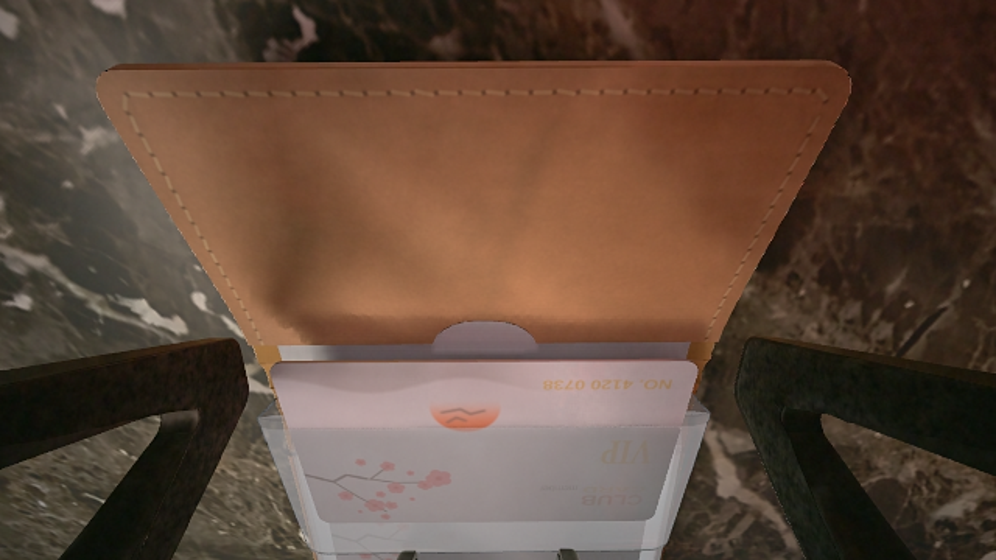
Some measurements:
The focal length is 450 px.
pre-approach gripper alignment for the white card at <371, 399> (millimetres; use signs: + is right and up):
-25, -11
jaw alignment to the surface at <196, 38> (millimetres; positive means right and up):
-53, 58
L/R offset from the jaws to the surface at <80, 476> (millimetres; count right as positive):
-115
axial distance tip to the surface at <80, 476> (millimetres):
26
